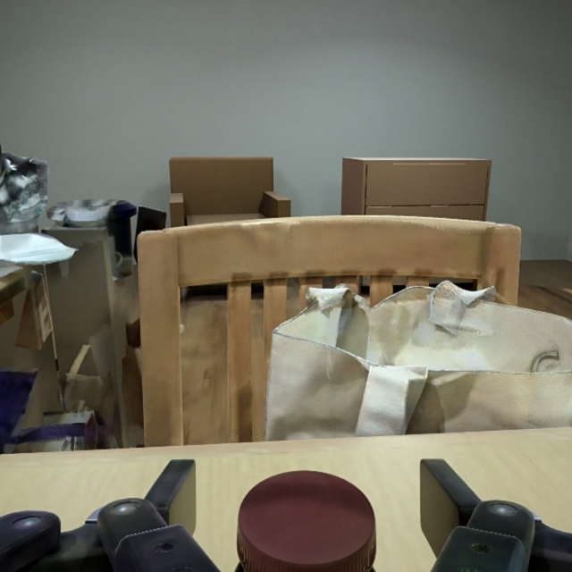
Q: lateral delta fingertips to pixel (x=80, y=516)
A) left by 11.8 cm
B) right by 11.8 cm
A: A) left by 11.8 cm
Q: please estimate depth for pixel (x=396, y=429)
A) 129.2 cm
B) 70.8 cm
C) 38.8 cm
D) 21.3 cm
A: C) 38.8 cm
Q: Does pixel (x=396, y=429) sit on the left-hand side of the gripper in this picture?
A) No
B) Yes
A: A) No
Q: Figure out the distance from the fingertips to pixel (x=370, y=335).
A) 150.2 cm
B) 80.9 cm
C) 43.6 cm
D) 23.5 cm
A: C) 43.6 cm
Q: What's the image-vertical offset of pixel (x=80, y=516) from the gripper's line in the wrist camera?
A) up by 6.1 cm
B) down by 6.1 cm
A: B) down by 6.1 cm
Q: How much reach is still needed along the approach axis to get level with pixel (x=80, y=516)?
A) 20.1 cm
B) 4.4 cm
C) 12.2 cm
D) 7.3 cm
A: C) 12.2 cm
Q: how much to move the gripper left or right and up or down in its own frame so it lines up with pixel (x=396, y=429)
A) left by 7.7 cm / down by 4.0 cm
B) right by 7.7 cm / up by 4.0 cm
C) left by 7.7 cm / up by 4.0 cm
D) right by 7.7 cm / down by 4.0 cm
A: D) right by 7.7 cm / down by 4.0 cm
